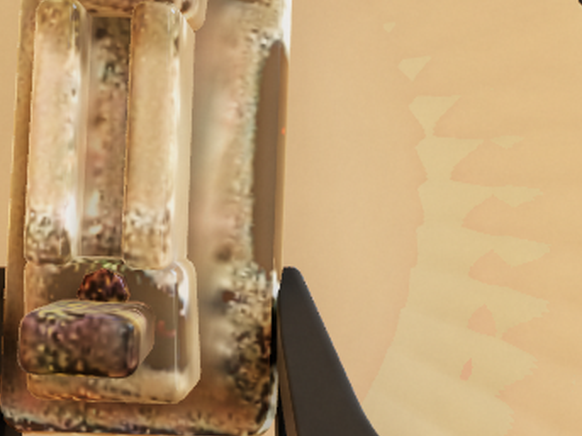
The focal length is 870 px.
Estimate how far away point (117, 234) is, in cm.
10.7
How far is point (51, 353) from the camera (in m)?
0.085
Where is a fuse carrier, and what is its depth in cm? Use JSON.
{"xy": [134, 89], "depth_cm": 10.2}
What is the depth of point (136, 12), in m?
0.102
